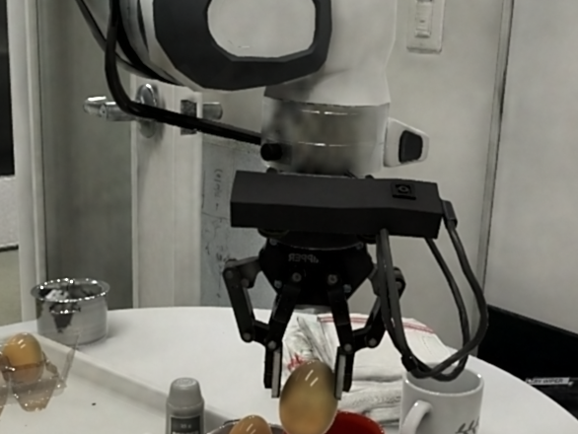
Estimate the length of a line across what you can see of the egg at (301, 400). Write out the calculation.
Real size ~ 4.5 cm
Edges: (279, 400), (338, 400)
Size in pixels = 338 - 279 = 59 px
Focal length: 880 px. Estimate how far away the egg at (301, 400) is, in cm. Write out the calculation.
Distance from the camera = focal length * real size / size in pixels = 880 * 4.5 / 59 = 67.1 cm
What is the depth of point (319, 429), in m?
0.666
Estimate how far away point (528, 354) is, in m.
1.373
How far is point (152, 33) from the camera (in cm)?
51.7
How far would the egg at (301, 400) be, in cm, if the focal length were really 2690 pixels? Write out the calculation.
Distance from the camera = focal length * real size / size in pixels = 2690 * 4.5 / 59 = 205.2 cm
